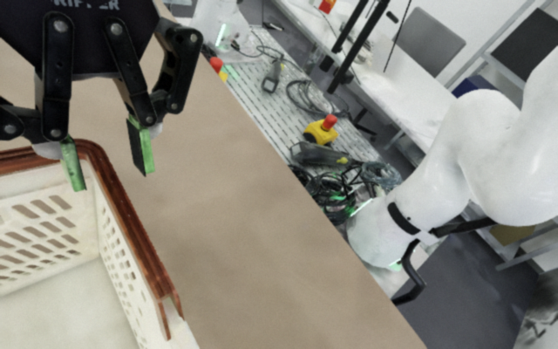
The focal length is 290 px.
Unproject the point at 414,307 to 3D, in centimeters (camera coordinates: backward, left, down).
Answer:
(-162.2, -75.7, 74.2)

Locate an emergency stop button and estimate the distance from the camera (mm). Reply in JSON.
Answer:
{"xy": [313, 131], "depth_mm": 856}

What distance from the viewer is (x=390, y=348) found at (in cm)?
45.1

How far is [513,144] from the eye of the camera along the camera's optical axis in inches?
15.35

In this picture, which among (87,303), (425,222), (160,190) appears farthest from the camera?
(425,222)

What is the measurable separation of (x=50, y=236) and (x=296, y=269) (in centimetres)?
32.8

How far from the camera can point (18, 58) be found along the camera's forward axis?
505 mm

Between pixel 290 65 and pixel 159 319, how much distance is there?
1090 mm

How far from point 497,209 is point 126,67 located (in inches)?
18.50

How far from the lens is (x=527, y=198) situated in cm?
37.6

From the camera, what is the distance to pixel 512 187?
0.383 metres

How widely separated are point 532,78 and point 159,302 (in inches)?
19.98

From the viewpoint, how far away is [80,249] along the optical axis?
12.73 inches

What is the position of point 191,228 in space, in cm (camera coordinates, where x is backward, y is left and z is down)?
(-44.2, 13.3, 8.2)

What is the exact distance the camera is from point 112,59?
6.65 inches

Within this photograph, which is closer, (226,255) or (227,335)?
(227,335)

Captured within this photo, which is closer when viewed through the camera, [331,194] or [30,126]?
[30,126]

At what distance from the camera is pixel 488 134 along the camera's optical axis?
438mm
